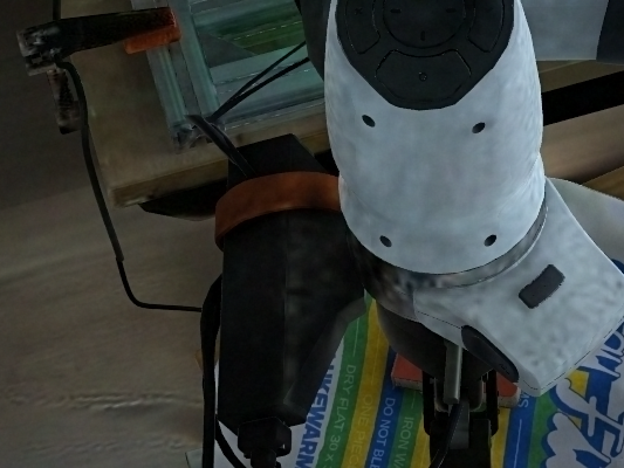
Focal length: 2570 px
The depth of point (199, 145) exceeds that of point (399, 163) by 0.79 m.
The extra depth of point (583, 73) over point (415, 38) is 0.84 m.
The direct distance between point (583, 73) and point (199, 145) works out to 0.28 m.
